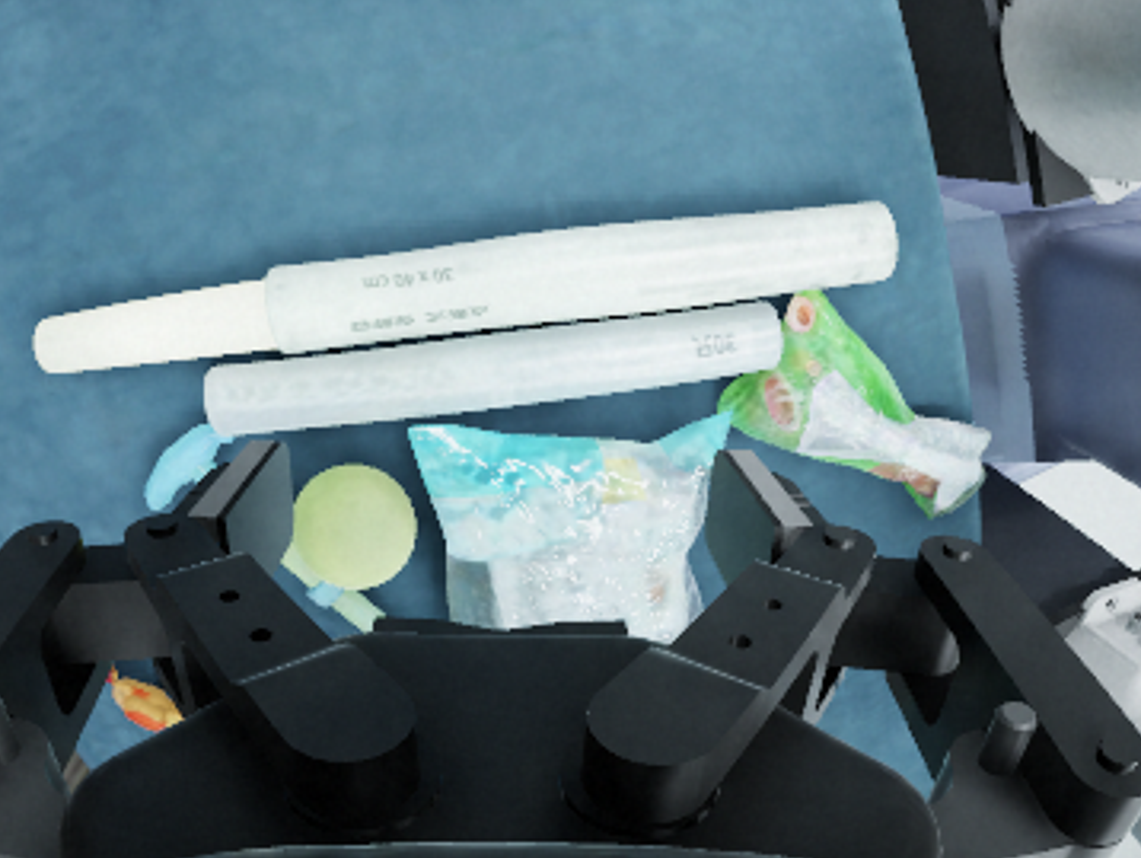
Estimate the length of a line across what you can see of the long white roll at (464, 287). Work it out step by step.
Real span ≈ 4.4 cm
Opposite edges: (459, 242), (470, 331)
Span in the image = sqrt((470 - 459)^2 + (331 - 242)^2) = 90 px
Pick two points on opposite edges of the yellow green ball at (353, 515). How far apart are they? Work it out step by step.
Real span ≈ 6.4 cm
Opposite edges: (353, 466), (353, 589)
Span in the image = 589 - 466 = 123 px
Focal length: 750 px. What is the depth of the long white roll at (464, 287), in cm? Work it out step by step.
Depth = focal length * real span / span in the image = 750 * 4.4 / 90 = 36.7 cm
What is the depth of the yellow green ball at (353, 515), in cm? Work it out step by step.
Depth = focal length * real span / span in the image = 750 * 6.4 / 123 = 39.0 cm
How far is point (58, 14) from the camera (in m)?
0.345
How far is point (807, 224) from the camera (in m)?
0.364
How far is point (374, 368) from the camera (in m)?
0.372
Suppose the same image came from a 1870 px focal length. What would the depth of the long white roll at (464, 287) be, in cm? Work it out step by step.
Depth = focal length * real span / span in the image = 1870 * 4.4 / 90 = 91.4 cm
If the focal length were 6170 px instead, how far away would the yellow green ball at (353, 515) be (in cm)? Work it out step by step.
Depth = focal length * real span / span in the image = 6170 * 6.4 / 123 = 321.0 cm
